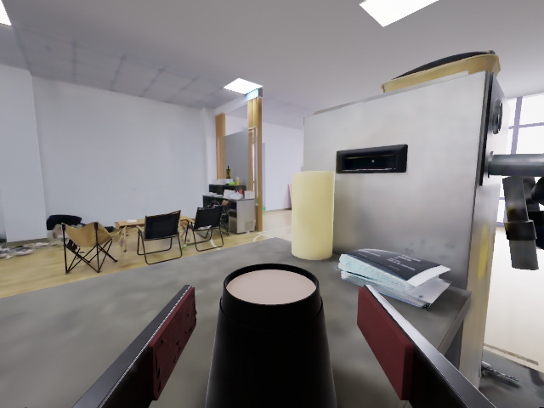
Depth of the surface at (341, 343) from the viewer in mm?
191

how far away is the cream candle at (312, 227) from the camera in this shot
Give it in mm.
379

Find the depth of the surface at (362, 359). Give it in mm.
175

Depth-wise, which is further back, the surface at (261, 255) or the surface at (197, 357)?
surface at (261, 255)

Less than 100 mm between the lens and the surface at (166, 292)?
No.

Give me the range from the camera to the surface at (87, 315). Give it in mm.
230

